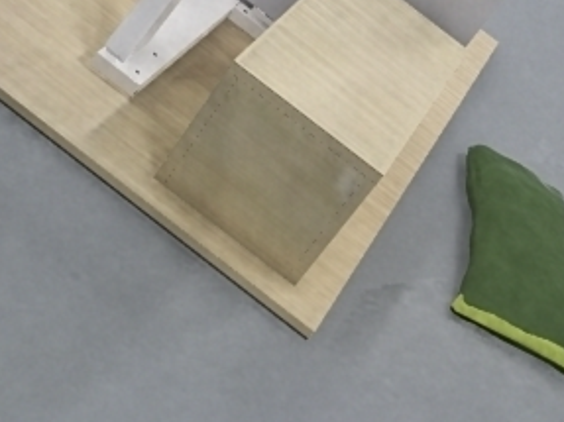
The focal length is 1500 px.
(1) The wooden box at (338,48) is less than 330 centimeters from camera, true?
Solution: yes
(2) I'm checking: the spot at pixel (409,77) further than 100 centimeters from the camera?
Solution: yes
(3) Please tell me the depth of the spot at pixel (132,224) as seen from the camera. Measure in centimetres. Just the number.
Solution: 203
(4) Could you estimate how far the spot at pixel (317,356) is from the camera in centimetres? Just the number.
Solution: 204
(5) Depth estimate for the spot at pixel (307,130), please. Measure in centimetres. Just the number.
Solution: 198
